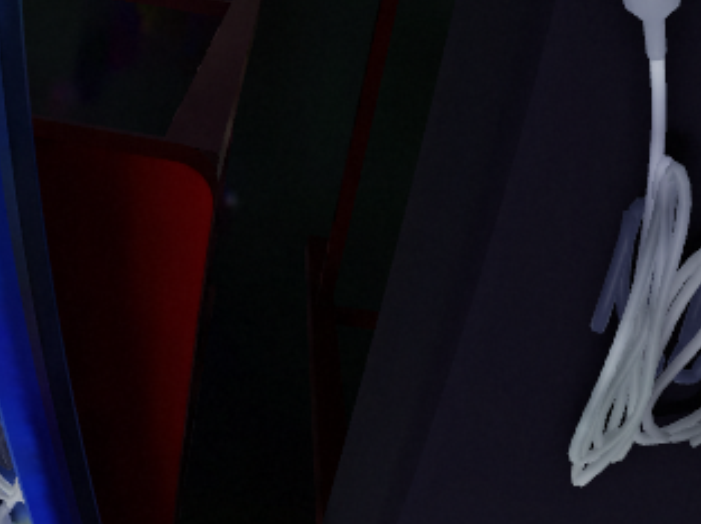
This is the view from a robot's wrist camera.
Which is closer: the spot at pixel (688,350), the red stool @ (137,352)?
spot at pixel (688,350)
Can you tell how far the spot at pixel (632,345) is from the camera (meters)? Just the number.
0.209
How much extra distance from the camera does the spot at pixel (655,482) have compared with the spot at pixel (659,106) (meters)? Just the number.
0.073
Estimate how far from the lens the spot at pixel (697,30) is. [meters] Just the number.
0.176
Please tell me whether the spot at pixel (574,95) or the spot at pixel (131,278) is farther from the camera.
spot at pixel (131,278)
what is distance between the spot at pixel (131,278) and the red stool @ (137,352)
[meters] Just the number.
0.031
